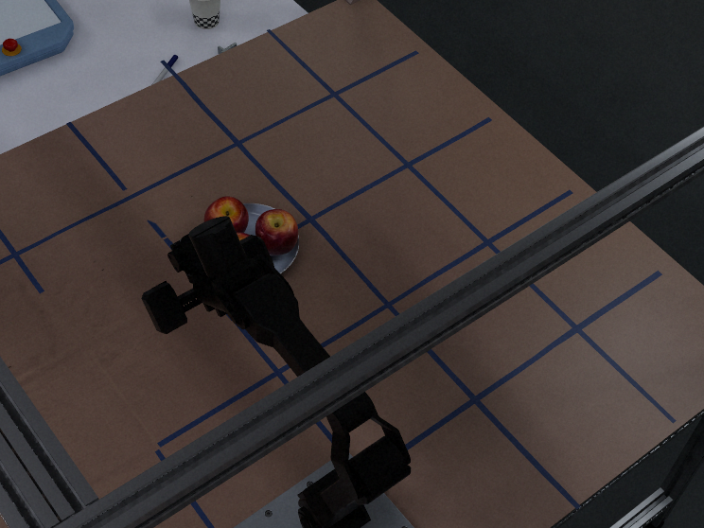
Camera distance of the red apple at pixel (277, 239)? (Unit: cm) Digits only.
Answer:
196
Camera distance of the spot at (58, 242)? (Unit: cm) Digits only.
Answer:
202
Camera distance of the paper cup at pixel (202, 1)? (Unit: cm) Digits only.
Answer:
245
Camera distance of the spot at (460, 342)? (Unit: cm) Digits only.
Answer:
192
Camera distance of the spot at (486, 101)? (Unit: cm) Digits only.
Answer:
229
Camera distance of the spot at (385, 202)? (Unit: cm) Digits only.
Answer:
211
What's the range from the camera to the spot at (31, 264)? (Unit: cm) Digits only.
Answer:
199
